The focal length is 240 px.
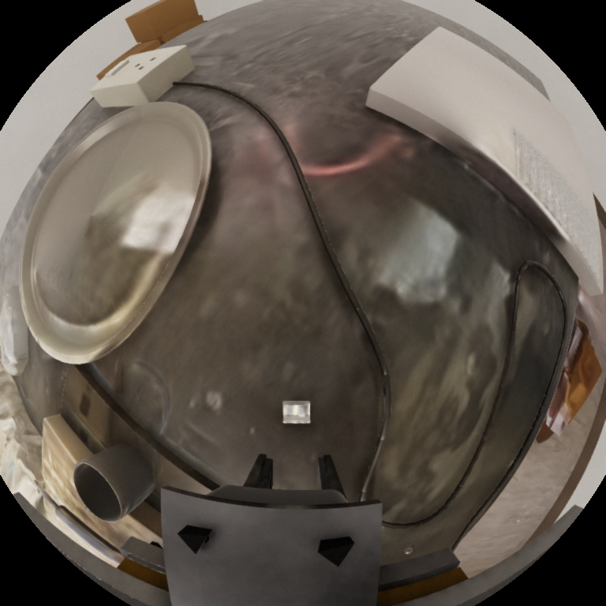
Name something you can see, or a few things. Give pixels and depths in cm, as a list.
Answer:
- connector (290, 413): 13.0 cm
- pale rectangular panel (439, 80): 14.8 cm
- black cord (368, 331): 13.3 cm
- metal dish (112, 250): 14.2 cm
- dark grey hollow cylinder (119, 465): 9.6 cm

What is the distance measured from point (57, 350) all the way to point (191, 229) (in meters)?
0.160

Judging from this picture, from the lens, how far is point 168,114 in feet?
0.494

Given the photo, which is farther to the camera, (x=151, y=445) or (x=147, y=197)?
(x=147, y=197)

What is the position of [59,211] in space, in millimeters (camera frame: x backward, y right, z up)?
(-148, -261, 98)

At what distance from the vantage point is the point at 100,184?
0.150 meters

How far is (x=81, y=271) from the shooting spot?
14.1cm

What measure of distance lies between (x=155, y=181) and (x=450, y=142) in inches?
9.82

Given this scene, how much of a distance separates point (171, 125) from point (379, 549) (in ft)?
0.889

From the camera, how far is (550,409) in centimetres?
61.9

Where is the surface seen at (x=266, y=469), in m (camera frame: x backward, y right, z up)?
(-0.093, -0.017, -0.079)

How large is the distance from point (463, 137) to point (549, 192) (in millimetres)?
115

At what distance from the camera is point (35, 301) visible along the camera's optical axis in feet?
0.444

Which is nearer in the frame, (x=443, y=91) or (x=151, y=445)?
(x=151, y=445)

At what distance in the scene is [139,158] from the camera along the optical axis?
15.1 cm

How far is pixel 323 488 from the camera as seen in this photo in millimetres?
79

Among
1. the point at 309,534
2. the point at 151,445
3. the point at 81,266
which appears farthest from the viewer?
the point at 81,266

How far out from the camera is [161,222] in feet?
0.471
